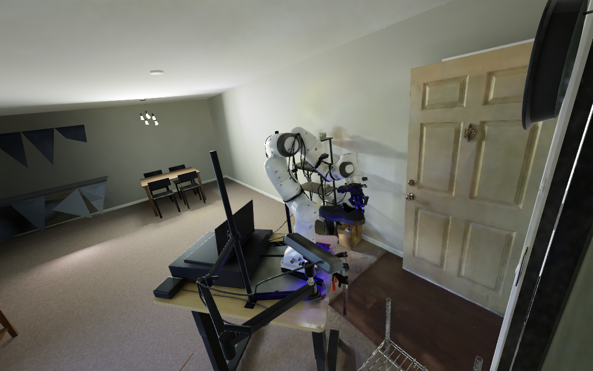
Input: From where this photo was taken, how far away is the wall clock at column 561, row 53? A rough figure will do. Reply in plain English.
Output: The range from the camera to the wall clock at column 561, row 53 is 0.4 m.
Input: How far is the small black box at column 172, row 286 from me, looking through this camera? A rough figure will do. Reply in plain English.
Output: The photo places the small black box at column 172, row 286 at a depth of 1.1 m.
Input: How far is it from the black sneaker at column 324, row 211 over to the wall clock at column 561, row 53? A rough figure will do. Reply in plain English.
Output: The distance of the black sneaker at column 324, row 211 from the wall clock at column 561, row 53 is about 1.1 m.
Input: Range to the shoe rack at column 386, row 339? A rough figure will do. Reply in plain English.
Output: Looking through the camera, the shoe rack at column 386, row 339 is about 1.2 m away.
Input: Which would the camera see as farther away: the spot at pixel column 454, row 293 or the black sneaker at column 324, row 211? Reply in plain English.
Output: As for the spot at pixel column 454, row 293 and the black sneaker at column 324, row 211, the farther away is the spot at pixel column 454, row 293.
